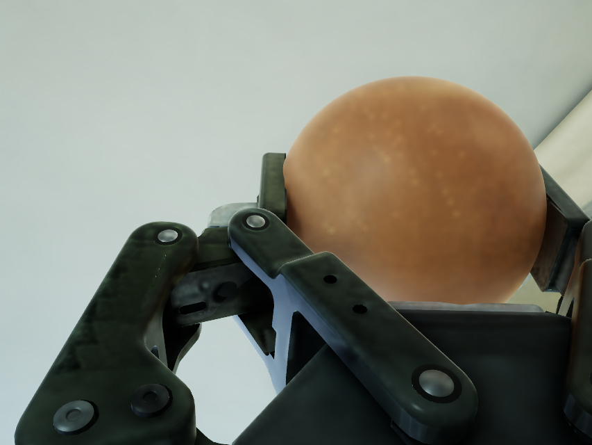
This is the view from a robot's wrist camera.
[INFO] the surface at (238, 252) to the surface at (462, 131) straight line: 56 millimetres.
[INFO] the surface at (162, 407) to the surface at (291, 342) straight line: 34 millimetres.
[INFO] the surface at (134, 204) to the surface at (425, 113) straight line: 195 millimetres.
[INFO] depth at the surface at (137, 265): 106 millimetres.
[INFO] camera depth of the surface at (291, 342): 106 millimetres.
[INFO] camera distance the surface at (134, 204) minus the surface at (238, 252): 167 millimetres.
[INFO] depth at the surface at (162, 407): 77 millimetres.
